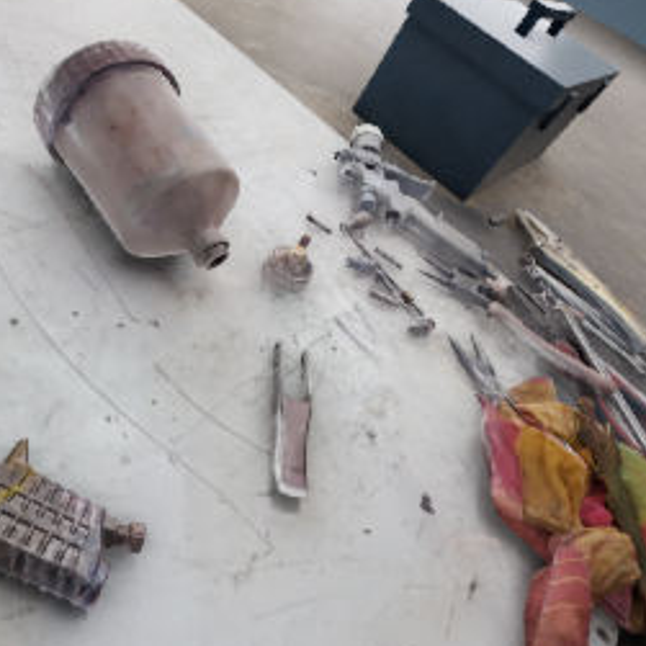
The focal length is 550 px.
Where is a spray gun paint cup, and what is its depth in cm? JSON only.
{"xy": [166, 147], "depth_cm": 31.3}
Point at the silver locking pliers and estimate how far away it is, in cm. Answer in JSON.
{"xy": [528, 225], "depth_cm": 64.2}
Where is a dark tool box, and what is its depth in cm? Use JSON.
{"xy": [505, 86], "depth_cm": 57.8}
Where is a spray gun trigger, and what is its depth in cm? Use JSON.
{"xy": [294, 438], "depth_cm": 30.5}
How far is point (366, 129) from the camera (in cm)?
57.4
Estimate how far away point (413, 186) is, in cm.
55.7
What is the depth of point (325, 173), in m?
0.55
